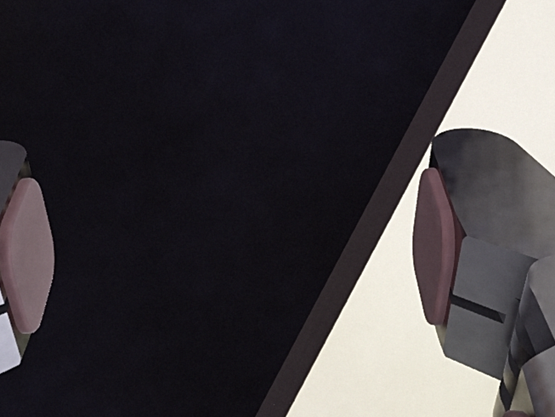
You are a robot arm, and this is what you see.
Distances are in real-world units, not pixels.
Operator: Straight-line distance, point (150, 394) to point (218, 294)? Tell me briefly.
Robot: The estimated distance from point (218, 294) to point (150, 394) is 20.8 centimeters.
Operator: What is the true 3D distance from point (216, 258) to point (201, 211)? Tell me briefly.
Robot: The distance from point (216, 258) to point (201, 211) is 8.7 centimeters.
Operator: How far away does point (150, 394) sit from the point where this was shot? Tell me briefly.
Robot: The camera's distance to point (150, 394) comes out to 109.3 centimeters.
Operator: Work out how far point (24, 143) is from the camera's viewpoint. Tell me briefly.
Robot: From the lens, point (24, 143) is about 93.8 centimeters away.
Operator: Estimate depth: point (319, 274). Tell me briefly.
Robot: The camera's distance to point (319, 274) comes out to 114.8 centimeters.
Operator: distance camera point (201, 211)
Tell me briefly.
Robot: The camera is separated from point (201, 211) by 105.2 centimeters.
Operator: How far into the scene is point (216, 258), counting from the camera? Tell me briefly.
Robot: The photo places point (216, 258) at a depth of 107.8 centimeters.
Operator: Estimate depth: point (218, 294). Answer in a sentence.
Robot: From the viewpoint of this photo, point (218, 294) is 109.4 centimeters away.
